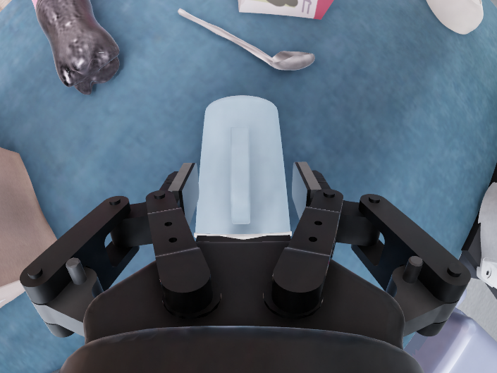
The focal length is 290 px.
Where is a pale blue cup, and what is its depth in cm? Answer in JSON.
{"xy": [247, 204], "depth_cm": 17.7}
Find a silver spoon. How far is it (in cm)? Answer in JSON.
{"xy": [289, 59], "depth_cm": 27.4}
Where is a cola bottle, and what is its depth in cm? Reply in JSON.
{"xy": [76, 28], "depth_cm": 21.4}
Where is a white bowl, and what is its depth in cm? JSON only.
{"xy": [464, 15], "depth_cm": 32.8}
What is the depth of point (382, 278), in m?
0.093
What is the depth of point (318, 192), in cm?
11.6
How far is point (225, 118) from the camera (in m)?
0.220
